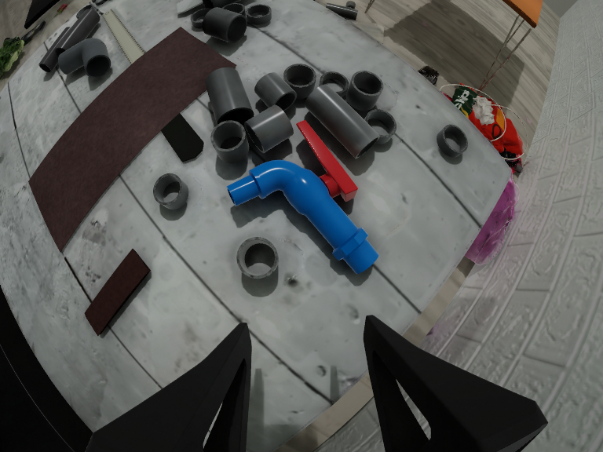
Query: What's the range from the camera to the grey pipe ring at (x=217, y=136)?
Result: 18.0 centimetres
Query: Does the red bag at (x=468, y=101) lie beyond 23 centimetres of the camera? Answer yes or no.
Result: Yes
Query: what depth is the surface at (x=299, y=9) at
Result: 22.6 centimetres
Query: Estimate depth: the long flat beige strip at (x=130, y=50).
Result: 20.4 centimetres
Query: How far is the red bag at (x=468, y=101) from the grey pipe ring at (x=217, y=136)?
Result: 60.7 centimetres
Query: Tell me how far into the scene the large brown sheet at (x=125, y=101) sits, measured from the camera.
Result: 19.5 centimetres
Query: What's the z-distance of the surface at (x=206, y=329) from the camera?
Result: 17.3 centimetres
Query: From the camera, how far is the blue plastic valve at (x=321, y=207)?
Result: 16.8 centimetres
